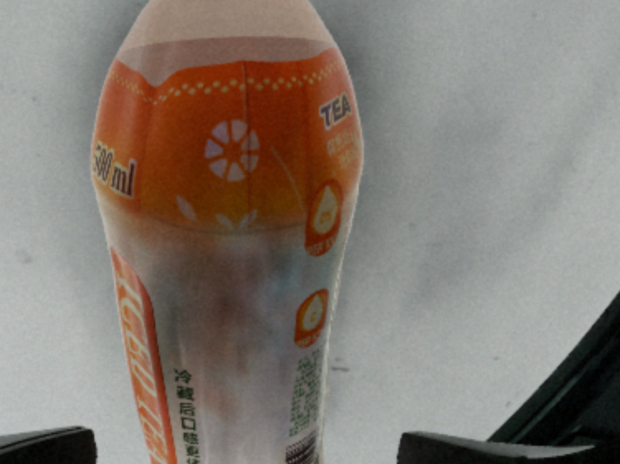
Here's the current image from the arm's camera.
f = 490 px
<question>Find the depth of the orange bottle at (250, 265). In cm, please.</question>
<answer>It's roughly 9.3 centimetres from the lens.</answer>
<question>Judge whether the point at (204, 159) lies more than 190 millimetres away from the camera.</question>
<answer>nope</answer>
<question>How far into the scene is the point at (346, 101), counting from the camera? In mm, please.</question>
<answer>Around 100 millimetres.</answer>
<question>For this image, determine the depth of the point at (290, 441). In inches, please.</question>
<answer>Roughly 5.2 inches from the viewpoint.</answer>
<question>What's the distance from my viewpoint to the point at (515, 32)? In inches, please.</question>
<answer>Estimated at 5.4 inches.</answer>
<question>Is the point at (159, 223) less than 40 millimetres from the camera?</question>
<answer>nope</answer>
